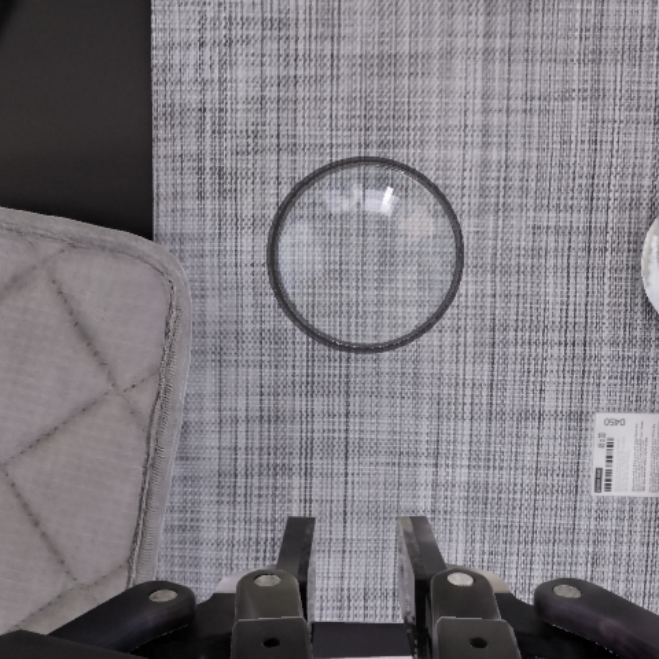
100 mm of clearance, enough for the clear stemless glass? Yes.
